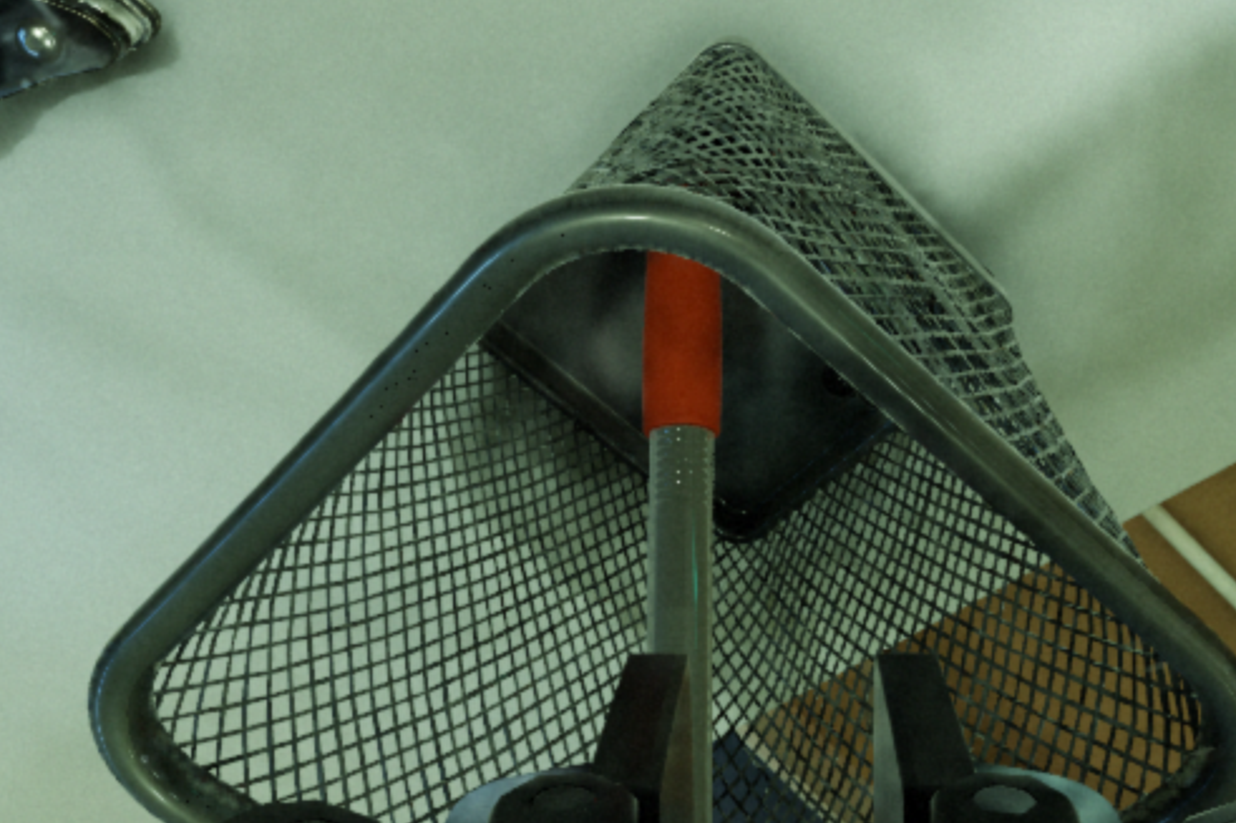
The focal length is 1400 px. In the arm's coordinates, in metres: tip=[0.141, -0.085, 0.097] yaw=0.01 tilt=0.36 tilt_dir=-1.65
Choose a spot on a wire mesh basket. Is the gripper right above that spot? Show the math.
Wire mesh basket: at (565, 295)
Going straight down, the gripper lands at: (801, 333)
Error right in the image ≈ -0.040 m
Error up in the image ≈ 0.007 m
Image right, in the arm's axes = (cos(yaw), sin(yaw)) = (cos(0.01), sin(0.01)) = (1.000, 0.010)
Image up, in the arm's axes = (-sin(yaw), cos(yaw)) = (-0.010, 1.000)
Move = error right × image right + error up × image up = -0.040 × (1.000, 0.010) + 0.007 × (-0.010, 1.000) = (-0.040, 0.007) m
New position = tip + move = (0.141, -0.085) + (-0.040, 0.007) = (0.101, -0.078) m
Length of the move = √((-0.040)² + 0.007²) = 0.041 m
Lined up (within 0.02 m)? 0.041 ≥ 0.02, so no
